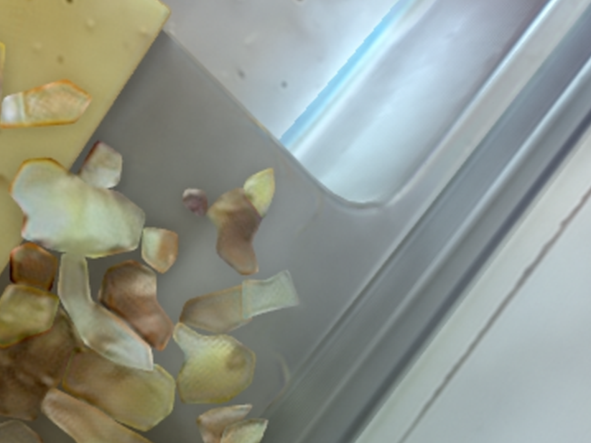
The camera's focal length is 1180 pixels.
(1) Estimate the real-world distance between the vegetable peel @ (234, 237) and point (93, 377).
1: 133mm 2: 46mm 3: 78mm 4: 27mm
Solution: 1
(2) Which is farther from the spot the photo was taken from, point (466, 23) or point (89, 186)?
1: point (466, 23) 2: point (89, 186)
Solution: 1
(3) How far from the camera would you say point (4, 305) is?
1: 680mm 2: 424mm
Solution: 1
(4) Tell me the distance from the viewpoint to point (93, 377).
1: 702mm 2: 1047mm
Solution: 1
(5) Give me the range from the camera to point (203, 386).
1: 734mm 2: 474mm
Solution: 1
